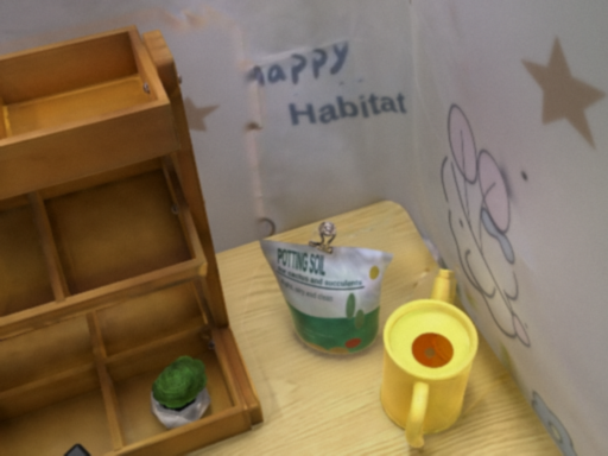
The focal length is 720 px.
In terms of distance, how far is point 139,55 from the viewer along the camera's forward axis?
0.612 metres

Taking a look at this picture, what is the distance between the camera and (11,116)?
633 mm

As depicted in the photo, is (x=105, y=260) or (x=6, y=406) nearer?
(x=105, y=260)

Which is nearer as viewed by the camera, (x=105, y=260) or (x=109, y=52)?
(x=109, y=52)

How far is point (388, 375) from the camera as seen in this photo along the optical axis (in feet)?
2.471

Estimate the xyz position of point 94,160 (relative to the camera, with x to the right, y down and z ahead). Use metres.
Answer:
(-0.165, -0.053, 0.569)

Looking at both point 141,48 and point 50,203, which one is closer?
point 141,48

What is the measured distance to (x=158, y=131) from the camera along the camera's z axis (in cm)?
57.3

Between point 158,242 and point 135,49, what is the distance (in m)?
0.201

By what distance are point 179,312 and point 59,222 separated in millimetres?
236

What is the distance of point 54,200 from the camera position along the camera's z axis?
72.9 cm

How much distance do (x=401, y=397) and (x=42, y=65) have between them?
0.474m

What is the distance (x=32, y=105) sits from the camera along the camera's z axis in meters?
0.644

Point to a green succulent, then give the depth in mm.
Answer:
(171, 404), 778 mm

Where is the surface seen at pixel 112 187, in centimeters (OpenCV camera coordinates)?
(-19.7, -4.2, 74.2)

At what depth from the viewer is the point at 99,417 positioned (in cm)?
81.5

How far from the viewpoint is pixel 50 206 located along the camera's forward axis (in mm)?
727

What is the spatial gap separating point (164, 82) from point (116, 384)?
0.407m

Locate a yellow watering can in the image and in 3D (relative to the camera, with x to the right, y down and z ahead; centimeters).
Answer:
(413, 374), at (10.7, 14.3, 70.7)
